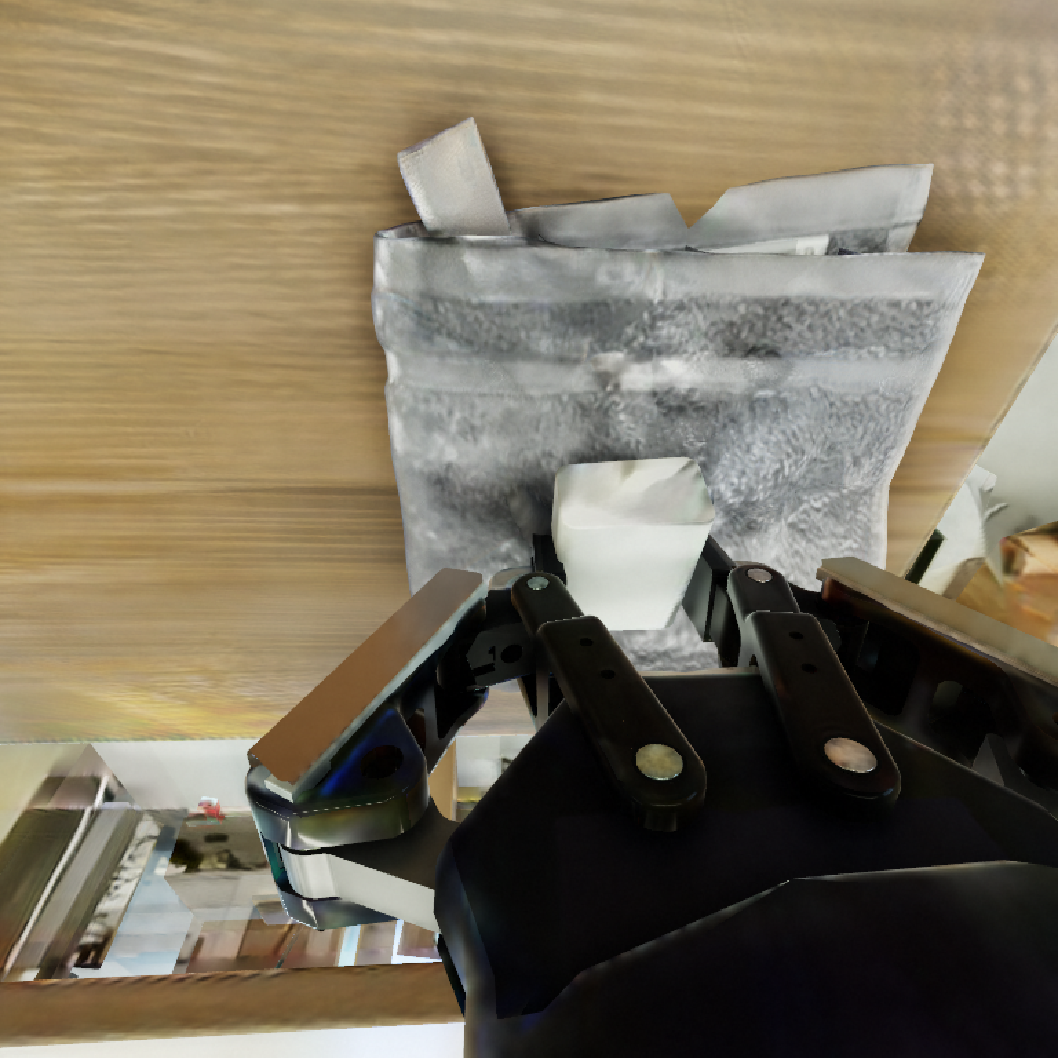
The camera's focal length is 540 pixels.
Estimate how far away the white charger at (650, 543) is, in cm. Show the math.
Real size ≈ 3.7 cm
Edges: (555, 550), (705, 540)
Size in pixels = √((705 - 555)² + (550 - 540)²) = 150 px
Distance from the camera = focal length × real size / size in pixels = 540 × 3.7 / 150 = 13.3 cm
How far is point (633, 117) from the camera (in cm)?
13.6
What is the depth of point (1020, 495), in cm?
110.7
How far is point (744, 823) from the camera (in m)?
0.070
